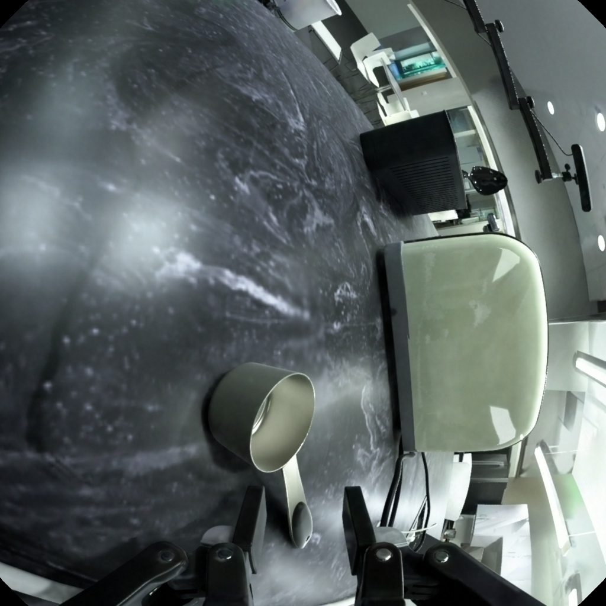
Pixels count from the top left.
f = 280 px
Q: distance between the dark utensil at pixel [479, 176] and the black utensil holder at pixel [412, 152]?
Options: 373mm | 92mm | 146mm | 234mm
234mm
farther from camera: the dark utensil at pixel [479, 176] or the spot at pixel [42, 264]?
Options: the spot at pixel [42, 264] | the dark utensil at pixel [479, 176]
the dark utensil at pixel [479, 176]
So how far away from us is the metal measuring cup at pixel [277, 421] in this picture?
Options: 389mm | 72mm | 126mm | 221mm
126mm
